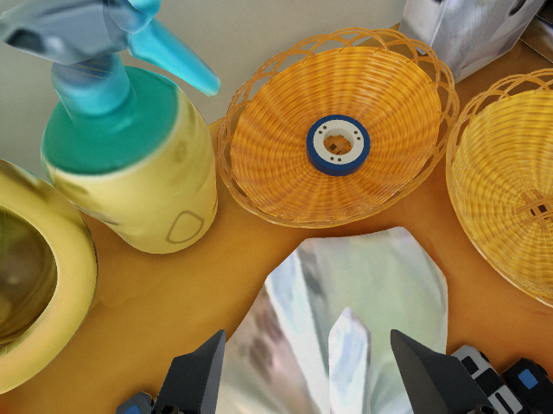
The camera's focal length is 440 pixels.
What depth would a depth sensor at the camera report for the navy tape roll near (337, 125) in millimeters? 367 mm
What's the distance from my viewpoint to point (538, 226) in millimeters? 347 mm
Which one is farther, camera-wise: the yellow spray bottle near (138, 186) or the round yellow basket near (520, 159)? the round yellow basket
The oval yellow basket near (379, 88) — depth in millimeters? 384 mm
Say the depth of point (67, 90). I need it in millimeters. 202 mm
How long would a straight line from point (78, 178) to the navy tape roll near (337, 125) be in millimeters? 212 mm
